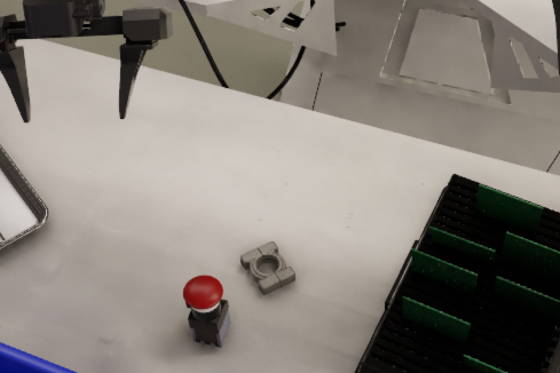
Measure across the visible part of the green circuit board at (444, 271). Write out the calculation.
Physical size ~ 6.0 cm
Edge pixels: (412, 259), (475, 284)
Size in pixels = sqrt((475 - 412)**2 + (284 - 259)**2) = 68 px
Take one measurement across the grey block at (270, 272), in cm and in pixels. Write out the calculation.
Physical size ~ 4.8 cm
Edge pixels: (255, 249), (280, 287)
Size in pixels = sqrt((280 - 255)**2 + (287 - 249)**2) = 45 px
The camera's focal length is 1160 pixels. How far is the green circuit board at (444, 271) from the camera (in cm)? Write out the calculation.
Distance from the camera = focal length * physical size / size in pixels = 1160 * 6.0 / 68 = 102.4 cm
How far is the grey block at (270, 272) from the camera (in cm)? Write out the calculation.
Distance from the camera = focal length * physical size / size in pixels = 1160 * 4.8 / 45 = 123.7 cm
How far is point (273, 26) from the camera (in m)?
1.50
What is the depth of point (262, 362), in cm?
110.2
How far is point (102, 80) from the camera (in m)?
1.41
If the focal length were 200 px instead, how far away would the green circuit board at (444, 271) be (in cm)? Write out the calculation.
Distance from the camera = focal length * physical size / size in pixels = 200 * 6.0 / 68 = 17.6 cm
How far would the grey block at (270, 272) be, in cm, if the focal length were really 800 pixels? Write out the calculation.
Distance from the camera = focal length * physical size / size in pixels = 800 * 4.8 / 45 = 85.3 cm
